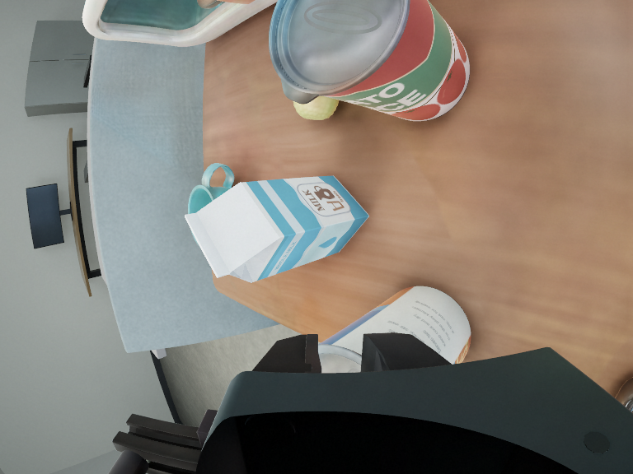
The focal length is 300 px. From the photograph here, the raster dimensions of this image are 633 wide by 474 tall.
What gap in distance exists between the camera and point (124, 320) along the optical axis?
40.7cm

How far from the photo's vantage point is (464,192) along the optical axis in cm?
14.7

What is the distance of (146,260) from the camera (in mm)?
412

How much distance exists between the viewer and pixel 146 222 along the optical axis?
0.405 metres

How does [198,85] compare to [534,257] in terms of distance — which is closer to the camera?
[534,257]

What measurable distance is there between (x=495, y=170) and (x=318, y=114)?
0.353 feet

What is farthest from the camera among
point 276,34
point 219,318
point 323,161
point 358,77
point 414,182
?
point 219,318

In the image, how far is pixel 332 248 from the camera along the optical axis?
0.196 metres

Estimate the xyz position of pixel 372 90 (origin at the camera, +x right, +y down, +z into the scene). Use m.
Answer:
(0.020, -0.052, 0.098)

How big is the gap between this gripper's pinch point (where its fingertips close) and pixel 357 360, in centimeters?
2.4

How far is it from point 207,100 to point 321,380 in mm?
344

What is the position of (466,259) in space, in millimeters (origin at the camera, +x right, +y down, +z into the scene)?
(82, 12, 153)

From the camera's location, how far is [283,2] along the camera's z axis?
0.335 ft

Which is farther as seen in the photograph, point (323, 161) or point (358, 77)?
point (323, 161)

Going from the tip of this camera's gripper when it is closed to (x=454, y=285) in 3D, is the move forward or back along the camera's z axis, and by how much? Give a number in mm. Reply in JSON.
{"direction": "forward", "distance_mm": 73}

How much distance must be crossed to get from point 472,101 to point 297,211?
110mm

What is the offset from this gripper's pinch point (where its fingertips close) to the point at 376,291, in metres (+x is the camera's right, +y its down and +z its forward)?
(0.032, -0.003, 0.111)

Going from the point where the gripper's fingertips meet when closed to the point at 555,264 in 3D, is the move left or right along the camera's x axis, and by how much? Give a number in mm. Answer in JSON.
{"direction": "right", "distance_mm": 112}

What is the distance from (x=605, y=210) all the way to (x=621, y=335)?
67 millimetres

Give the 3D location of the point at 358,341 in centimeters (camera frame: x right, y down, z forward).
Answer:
(1.7, 4.3, 11.7)

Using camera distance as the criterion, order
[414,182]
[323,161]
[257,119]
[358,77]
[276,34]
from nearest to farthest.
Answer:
[358,77] → [276,34] → [414,182] → [323,161] → [257,119]

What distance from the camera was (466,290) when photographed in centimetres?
15.5

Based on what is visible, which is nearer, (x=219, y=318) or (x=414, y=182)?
(x=414, y=182)

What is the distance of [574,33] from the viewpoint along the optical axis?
8.5 cm

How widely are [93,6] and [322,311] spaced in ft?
1.031

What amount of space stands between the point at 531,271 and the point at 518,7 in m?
0.140

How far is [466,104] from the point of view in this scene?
13.5 centimetres
